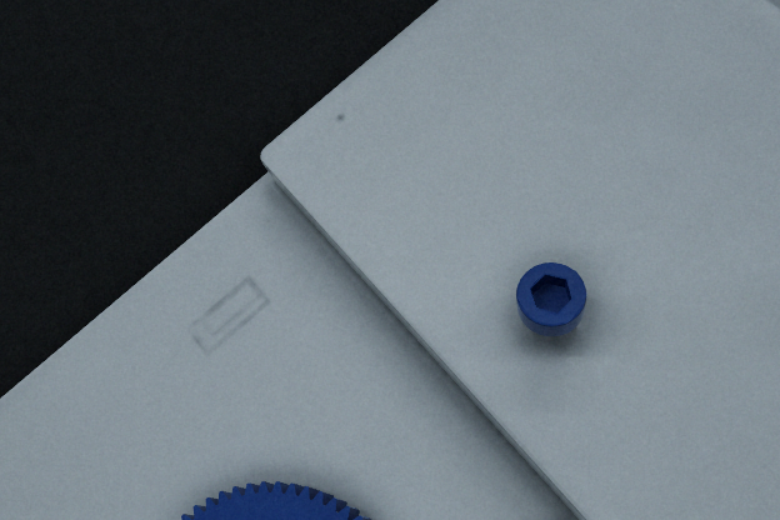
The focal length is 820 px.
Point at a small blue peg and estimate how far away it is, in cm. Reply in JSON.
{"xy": [561, 294], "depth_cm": 15.9}
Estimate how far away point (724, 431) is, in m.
0.152
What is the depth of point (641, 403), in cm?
15.8
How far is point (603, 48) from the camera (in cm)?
18.5
